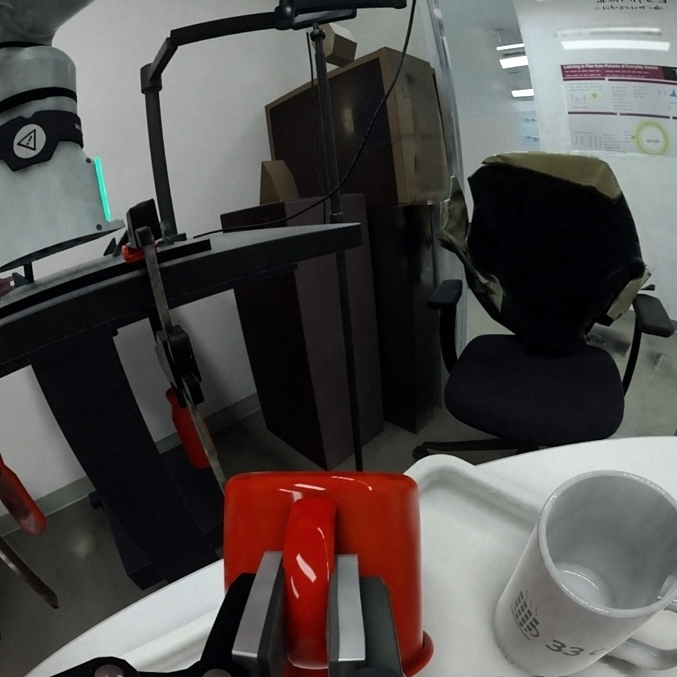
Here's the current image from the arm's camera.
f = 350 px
> Tell me: the office chair @ (545,400) or the white mug @ (586,578), which is nearer the camera?
The white mug.
> Tell me: the spot at pixel (611,483) or the spot at pixel (141,400), which is nearer the camera?
The spot at pixel (611,483).
> Tell me: the spot at pixel (451,264) or the spot at pixel (439,172), which is nearer the camera?
The spot at pixel (439,172).
> Tell me: the spot at pixel (285,349) or the spot at pixel (543,313), which is nearer the camera?
The spot at pixel (543,313).
> The spot at pixel (133,71) — depth (mm)? Write numbers in words.
Nine hundred twenty-six millimetres.
